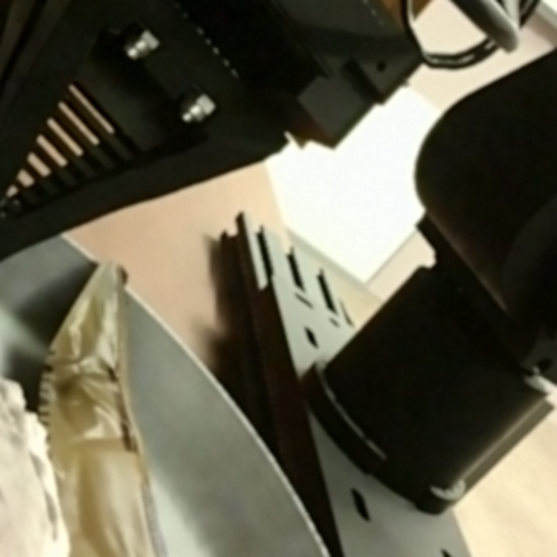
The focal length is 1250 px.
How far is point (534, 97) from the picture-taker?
415mm

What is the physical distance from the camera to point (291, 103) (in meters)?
0.28

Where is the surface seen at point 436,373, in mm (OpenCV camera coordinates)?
(52, 31, 423)

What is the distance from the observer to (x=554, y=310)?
0.39 m

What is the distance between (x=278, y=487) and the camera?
30.7 cm

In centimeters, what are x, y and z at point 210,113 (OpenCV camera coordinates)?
(-1.6, -3.9, 29.4)

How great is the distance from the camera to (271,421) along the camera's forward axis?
0.48 meters

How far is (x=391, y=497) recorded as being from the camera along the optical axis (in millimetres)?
432

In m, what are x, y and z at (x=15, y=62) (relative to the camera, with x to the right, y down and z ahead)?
(-0.062, -0.052, 0.292)

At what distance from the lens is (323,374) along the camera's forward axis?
452mm

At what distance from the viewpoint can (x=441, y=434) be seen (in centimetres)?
42.9

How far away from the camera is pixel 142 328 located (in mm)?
315
